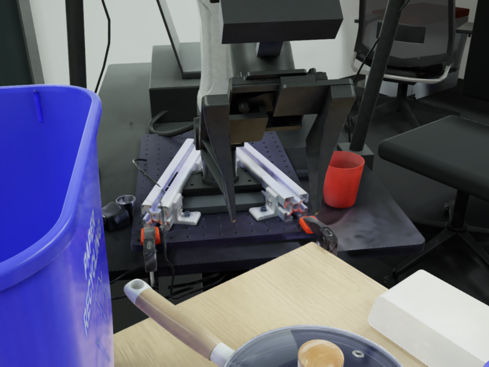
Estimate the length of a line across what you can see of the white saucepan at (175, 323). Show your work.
Actual size ≈ 2.4 cm
Opposite edges: (169, 332), (184, 312)
Size in the image = √((184 - 169)² + (332 - 312)²) = 25 px
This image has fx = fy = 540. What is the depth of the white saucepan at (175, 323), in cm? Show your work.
Depth = focal length × actual size / size in the image = 540 × 2.4 / 25 = 51.8 cm
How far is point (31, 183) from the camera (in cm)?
49.4
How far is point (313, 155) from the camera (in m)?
0.492
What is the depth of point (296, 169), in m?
1.064
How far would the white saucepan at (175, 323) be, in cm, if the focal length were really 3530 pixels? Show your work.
Depth = focal length × actual size / size in the image = 3530 × 2.4 / 25 = 338.9 cm
